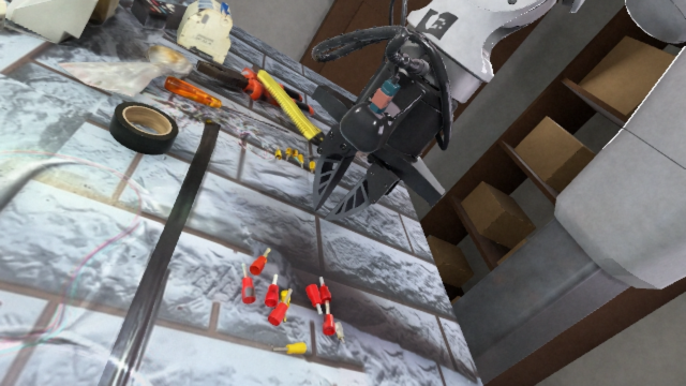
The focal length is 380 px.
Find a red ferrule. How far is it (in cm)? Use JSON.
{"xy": [249, 290], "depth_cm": 29.9}
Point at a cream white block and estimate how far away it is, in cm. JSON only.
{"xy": [211, 38], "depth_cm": 57.8}
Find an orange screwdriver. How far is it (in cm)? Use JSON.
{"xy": [177, 86], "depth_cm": 45.8}
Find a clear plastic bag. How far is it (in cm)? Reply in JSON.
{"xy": [176, 63], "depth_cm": 46.9}
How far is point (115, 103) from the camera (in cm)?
39.1
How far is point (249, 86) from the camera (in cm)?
56.7
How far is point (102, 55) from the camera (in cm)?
44.2
